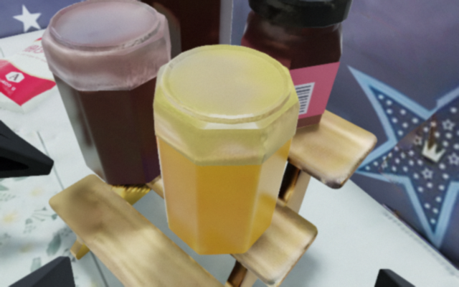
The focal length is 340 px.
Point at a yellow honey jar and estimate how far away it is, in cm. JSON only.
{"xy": [212, 209], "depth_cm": 17.6}
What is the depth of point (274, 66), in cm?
17.1
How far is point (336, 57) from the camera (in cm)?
19.0
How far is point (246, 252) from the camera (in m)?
0.22
